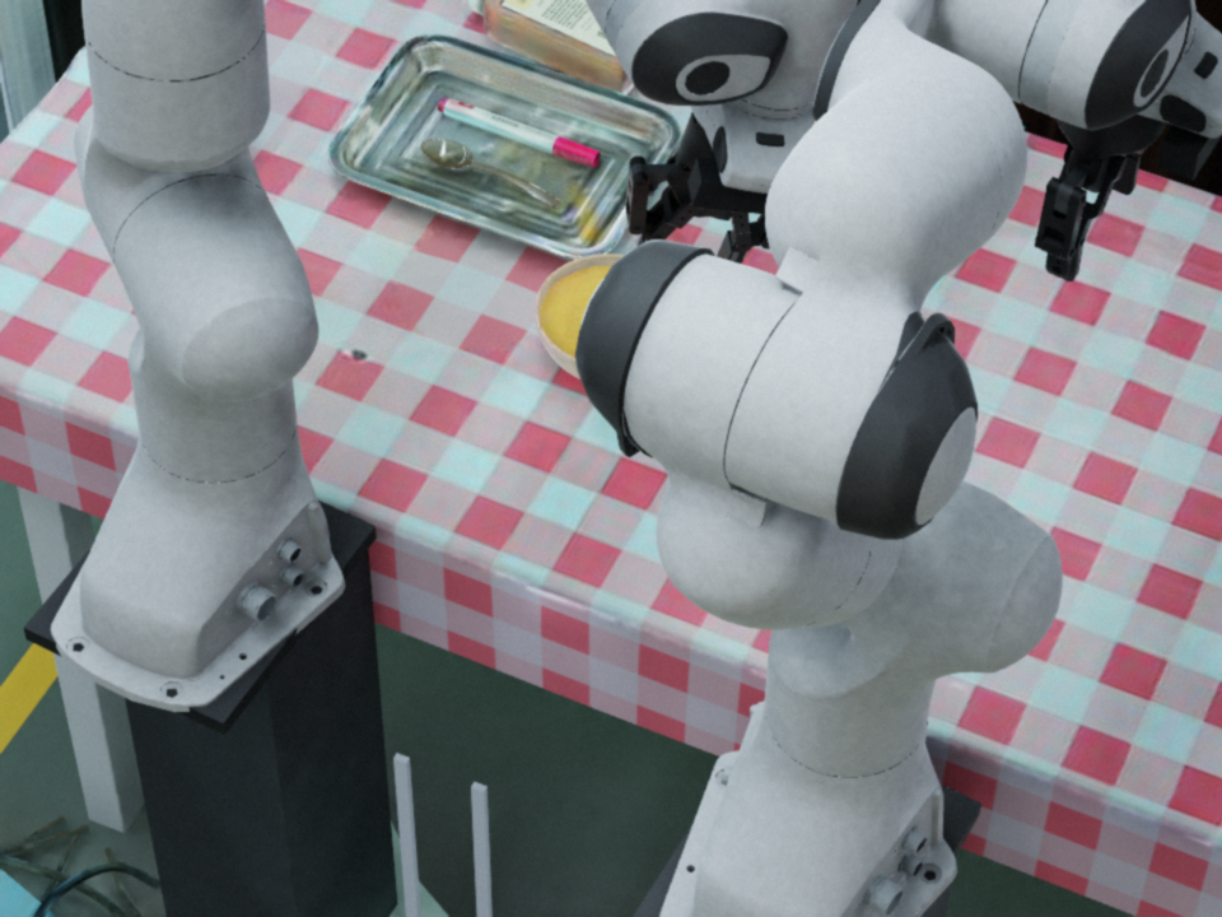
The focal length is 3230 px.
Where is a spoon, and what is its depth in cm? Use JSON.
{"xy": [447, 152], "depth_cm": 266.3}
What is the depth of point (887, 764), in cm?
213.1
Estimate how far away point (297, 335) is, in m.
2.070
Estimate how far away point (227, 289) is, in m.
2.046
